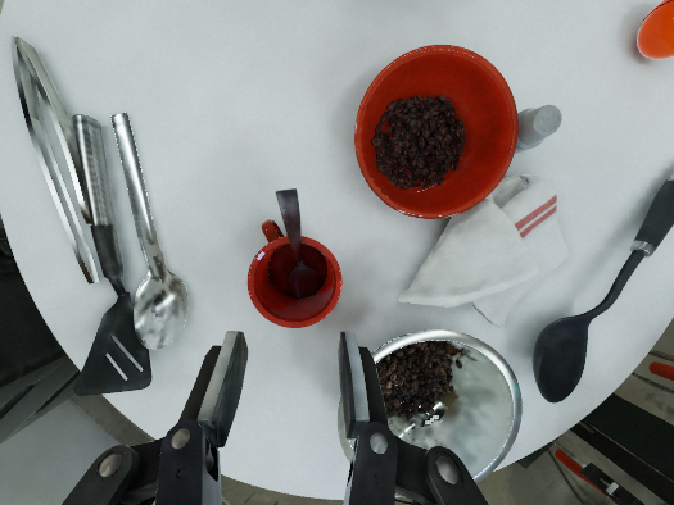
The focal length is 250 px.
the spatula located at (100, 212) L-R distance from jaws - 23 cm left
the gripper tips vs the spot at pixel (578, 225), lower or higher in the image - lower
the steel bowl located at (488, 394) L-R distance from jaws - 22 cm right
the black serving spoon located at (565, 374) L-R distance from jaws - 34 cm right
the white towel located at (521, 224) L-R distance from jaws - 24 cm right
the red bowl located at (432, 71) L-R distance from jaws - 13 cm right
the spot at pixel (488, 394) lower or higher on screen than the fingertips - lower
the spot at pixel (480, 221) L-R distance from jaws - 19 cm right
